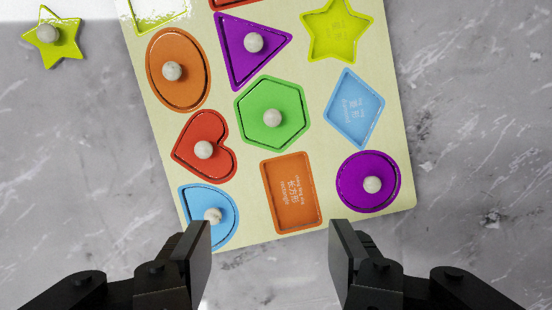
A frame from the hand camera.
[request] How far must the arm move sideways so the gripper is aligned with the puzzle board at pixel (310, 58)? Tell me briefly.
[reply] 2.8 centimeters right or so.
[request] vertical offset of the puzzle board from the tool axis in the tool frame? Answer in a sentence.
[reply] Offset is 7.8 centimeters up.
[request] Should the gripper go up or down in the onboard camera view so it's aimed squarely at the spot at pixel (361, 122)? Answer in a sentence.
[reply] Head up to aim at the spot at pixel (361, 122).
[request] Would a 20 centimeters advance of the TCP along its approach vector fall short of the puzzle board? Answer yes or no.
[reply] no
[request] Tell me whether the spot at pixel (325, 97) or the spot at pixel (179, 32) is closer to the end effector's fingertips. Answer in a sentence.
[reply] The answer is the spot at pixel (325, 97).
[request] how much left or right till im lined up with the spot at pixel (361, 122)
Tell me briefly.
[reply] For the spot at pixel (361, 122): 6.7 centimeters right.
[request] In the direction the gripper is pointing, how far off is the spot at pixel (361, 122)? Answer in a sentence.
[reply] That'd be 14.2 centimeters.
